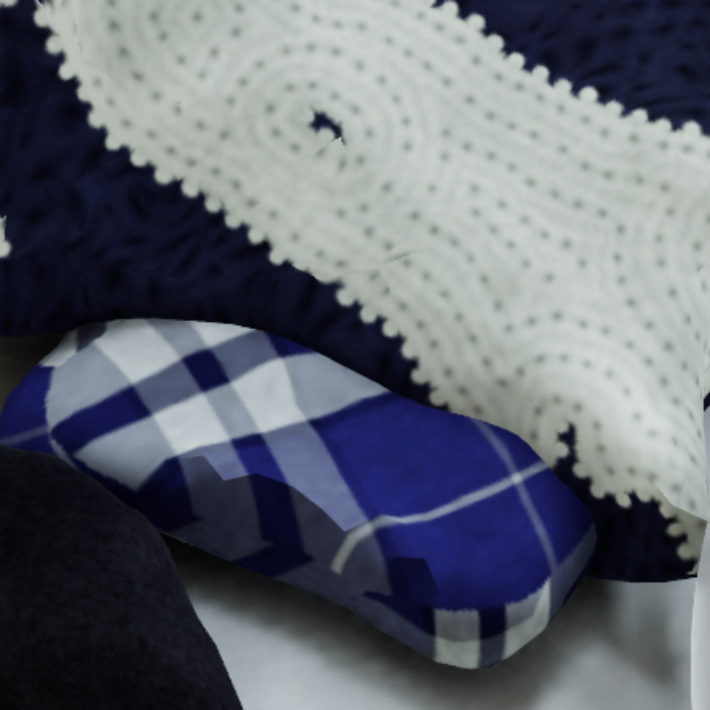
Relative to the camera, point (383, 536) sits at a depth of 0.533 m.
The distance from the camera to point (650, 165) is 0.544 m.
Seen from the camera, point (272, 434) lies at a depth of 0.547 m.
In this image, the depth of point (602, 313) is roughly 0.542 m.
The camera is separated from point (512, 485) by 0.544 m.
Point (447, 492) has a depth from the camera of 0.543 m.
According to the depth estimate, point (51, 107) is 0.545 m from the camera.
